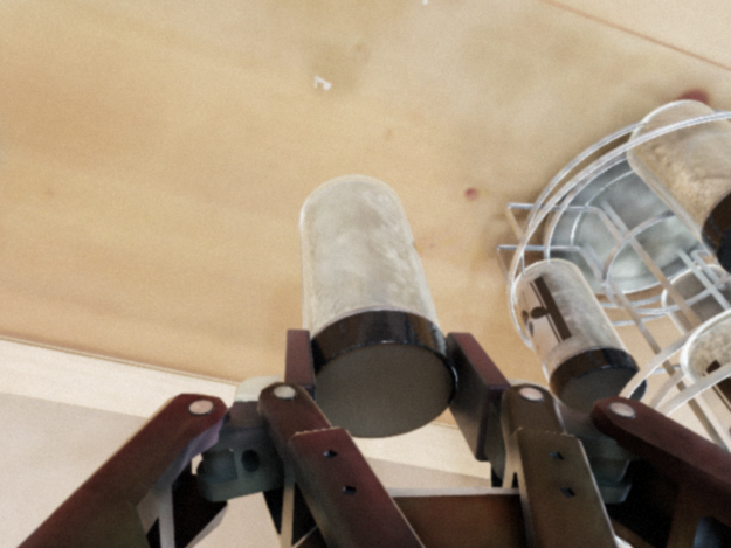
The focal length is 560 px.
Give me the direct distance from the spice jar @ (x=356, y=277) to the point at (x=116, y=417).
10.9 in.
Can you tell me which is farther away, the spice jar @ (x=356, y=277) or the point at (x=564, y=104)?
The point at (x=564, y=104).
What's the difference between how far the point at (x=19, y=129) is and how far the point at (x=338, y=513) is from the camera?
8.1 in.
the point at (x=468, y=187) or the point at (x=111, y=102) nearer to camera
The point at (x=111, y=102).
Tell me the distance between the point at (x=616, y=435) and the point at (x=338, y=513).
2.8 in.
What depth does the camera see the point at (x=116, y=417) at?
14.4 in.
